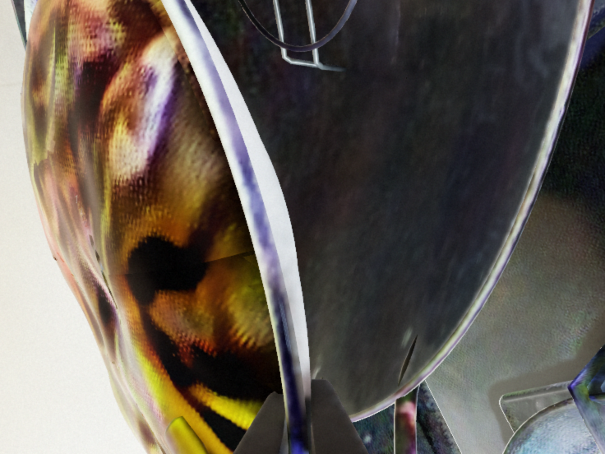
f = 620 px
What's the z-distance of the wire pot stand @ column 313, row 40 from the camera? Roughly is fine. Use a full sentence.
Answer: Measured from the camera, the wire pot stand @ column 313, row 40 is 32 centimeters away.
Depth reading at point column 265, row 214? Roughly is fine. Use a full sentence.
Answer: The estimated depth of point column 265, row 214 from the camera is 9 centimeters.
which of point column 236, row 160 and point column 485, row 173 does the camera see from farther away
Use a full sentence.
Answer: Between point column 236, row 160 and point column 485, row 173, the object deeper in the scene is point column 485, row 173.
